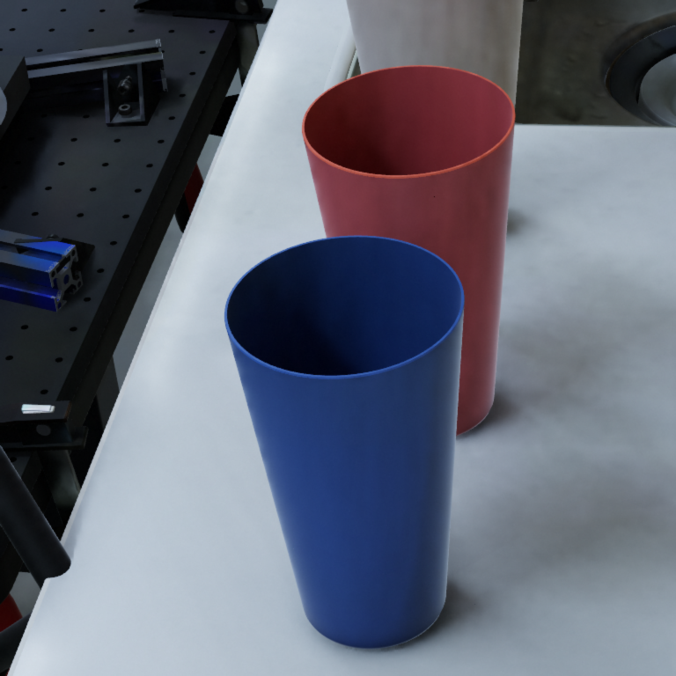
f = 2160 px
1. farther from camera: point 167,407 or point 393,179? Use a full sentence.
Comparing point 167,407 with point 393,179, the object at greater depth is point 167,407.
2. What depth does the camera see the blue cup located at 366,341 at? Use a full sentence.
The blue cup located at 366,341 has a depth from the camera of 87.3 cm.
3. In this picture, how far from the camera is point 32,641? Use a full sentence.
The depth of point 32,641 is 90.4 cm.
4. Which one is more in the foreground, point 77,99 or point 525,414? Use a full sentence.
Between point 77,99 and point 525,414, the one closer to the camera is point 525,414.
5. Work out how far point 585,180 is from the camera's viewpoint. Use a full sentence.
From the lens, point 585,180 is about 115.0 cm away.
